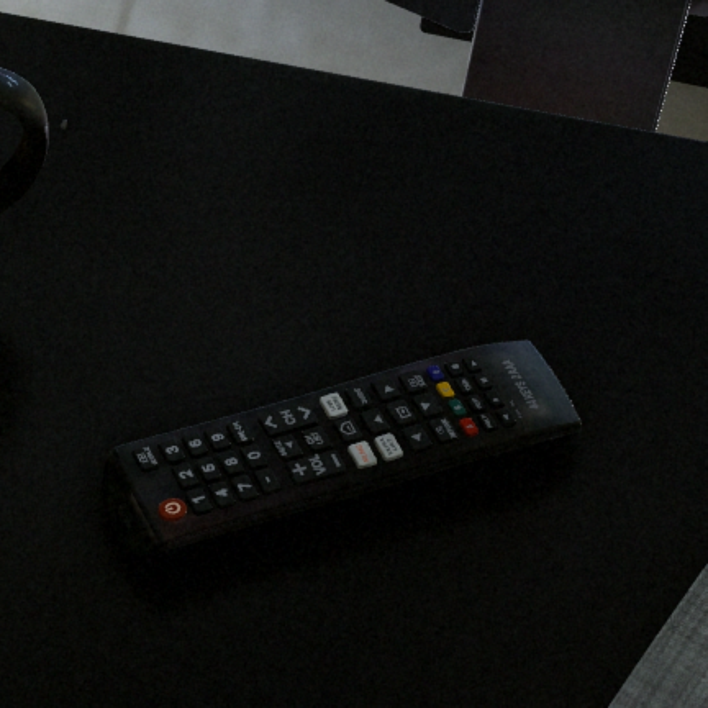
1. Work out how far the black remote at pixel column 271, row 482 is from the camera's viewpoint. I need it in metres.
From the viewpoint of this photo, the black remote at pixel column 271, row 482 is 1.43 m away.
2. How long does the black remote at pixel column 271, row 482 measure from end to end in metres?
The longest visible dimension of the black remote at pixel column 271, row 482 is 0.17 m.
